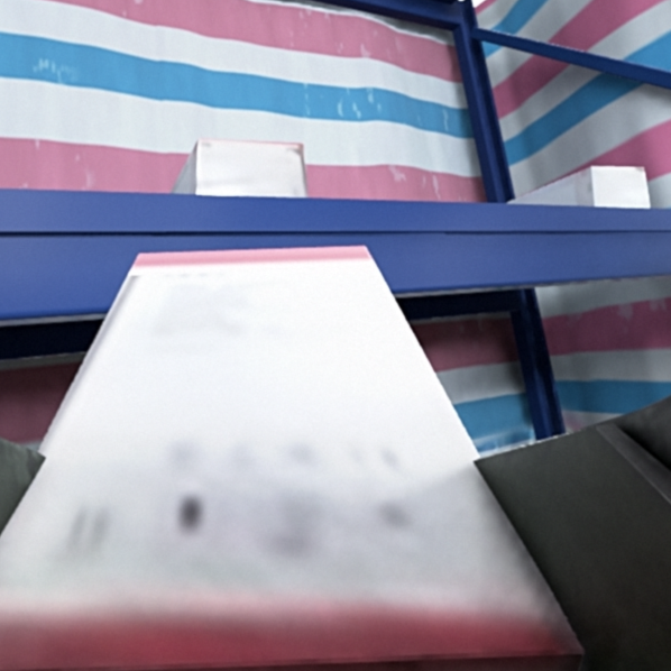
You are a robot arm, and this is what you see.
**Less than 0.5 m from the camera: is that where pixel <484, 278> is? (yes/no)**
Yes.

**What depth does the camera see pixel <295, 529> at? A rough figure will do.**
It's about 0.07 m away.

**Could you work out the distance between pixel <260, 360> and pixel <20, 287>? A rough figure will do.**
Around 0.16 m.

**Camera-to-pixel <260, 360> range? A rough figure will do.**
About 0.10 m.

